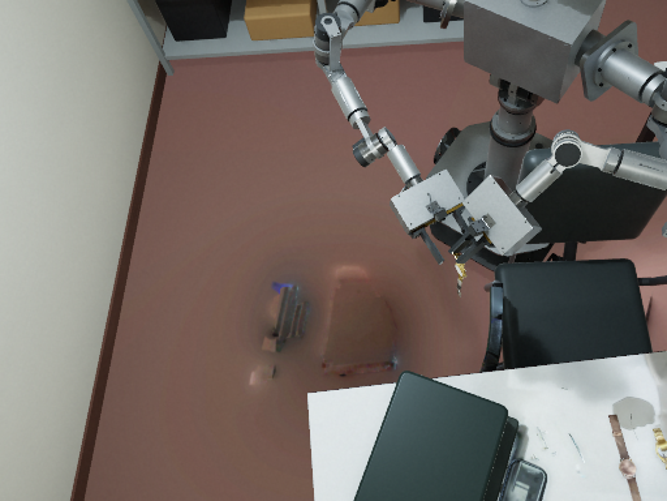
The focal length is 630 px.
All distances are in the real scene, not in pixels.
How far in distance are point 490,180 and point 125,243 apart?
76.79 inches

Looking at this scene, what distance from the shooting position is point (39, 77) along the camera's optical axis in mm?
2181

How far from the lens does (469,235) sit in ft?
4.263

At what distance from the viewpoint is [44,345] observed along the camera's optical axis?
85.92 inches

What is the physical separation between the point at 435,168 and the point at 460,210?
1.099 m

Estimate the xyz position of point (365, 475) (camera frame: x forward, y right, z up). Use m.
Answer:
(1.443, 0.073, -0.517)

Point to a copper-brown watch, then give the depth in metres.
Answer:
(625, 470), 1.486 metres

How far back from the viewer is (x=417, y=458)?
56.82 inches

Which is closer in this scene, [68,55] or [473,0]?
[473,0]

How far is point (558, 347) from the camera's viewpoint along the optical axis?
6.339 feet

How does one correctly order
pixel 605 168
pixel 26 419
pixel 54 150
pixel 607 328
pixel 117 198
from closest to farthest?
pixel 605 168, pixel 607 328, pixel 26 419, pixel 54 150, pixel 117 198

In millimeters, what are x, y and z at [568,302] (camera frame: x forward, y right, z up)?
(1988, 745, -163)

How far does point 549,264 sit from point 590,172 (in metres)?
0.482

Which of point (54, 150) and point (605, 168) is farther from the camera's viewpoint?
point (54, 150)

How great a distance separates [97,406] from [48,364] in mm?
373

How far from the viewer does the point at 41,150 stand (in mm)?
2181

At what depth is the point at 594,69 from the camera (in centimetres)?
148.5

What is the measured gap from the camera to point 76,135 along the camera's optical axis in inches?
94.73
